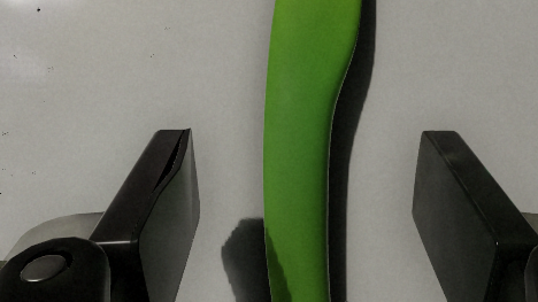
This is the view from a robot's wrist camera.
- pixel 405,219 relative offset (hand frame) (centimeters; use signs: + is right and up and forward): 2.5, -2.1, 0.8
- measured depth of pixel 182,126 (centimeters): 12.1
- sideways offset of pixel 361,148 from fingertips (centimeters; use signs: + is right): 1.5
